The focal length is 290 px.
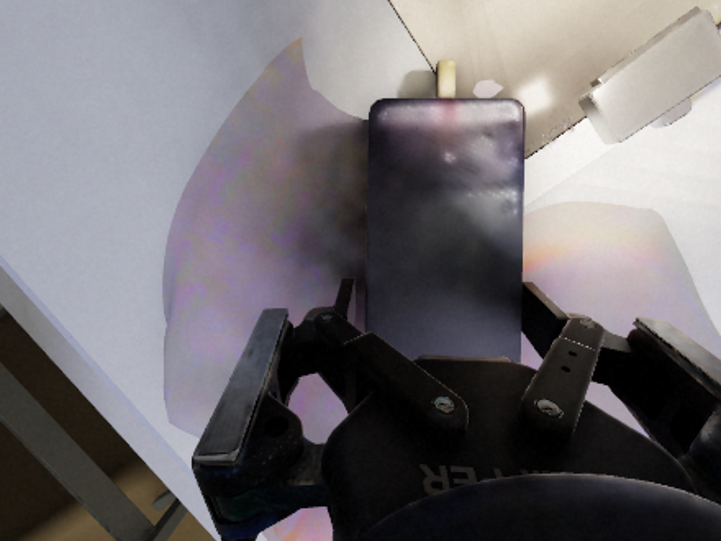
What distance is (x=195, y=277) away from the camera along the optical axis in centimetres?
17.7

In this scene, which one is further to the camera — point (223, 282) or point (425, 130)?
point (223, 282)

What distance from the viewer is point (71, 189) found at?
19.7 cm

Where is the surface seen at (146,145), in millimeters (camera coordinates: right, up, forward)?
(-131, 77, 185)

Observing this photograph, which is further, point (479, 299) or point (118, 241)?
point (118, 241)

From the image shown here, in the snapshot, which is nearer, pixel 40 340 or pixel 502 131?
pixel 502 131

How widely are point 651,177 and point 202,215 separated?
254 mm

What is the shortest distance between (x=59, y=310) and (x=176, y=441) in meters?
0.127

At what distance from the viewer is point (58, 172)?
19.6cm

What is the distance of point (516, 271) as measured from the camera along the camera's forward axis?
142 mm

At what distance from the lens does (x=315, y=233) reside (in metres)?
0.173

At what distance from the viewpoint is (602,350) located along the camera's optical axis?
0.337 feet

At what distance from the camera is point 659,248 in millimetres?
157

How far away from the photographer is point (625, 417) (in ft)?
0.544

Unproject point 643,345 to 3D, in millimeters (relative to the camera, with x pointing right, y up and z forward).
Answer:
(98, -26, 97)

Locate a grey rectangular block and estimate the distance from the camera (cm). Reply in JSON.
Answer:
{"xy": [654, 89], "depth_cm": 13.7}

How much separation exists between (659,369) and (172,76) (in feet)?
0.890

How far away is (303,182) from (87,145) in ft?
0.466
